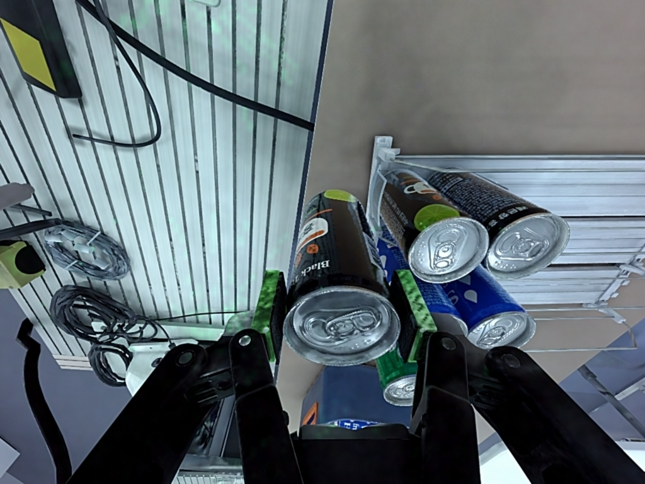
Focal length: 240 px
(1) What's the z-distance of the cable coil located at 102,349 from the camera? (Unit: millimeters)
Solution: 518 mm
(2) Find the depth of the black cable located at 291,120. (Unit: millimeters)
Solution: 313 mm
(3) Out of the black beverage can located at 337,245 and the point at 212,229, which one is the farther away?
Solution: the point at 212,229
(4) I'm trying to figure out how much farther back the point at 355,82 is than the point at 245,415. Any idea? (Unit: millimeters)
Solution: 152 mm
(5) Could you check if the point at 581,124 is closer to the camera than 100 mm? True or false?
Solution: false
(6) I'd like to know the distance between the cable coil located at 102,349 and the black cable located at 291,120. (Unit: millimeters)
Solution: 627 mm
